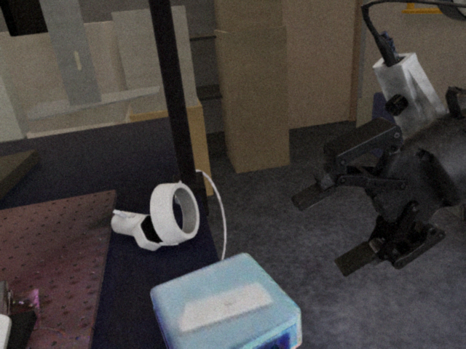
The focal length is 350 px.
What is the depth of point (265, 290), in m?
0.359
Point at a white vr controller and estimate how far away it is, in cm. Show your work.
Position in the image: (146, 227)
Edges: (128, 234), (196, 201)
Size in pixels = sqrt((196 - 128)^2 + (234 - 201)^2) = 76 px
True size ≈ 11.1 cm
Depth = focal length * true size / size in pixels = 350 * 11.1 / 76 = 51.1 cm
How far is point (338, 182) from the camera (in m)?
0.296
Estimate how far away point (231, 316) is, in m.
0.333
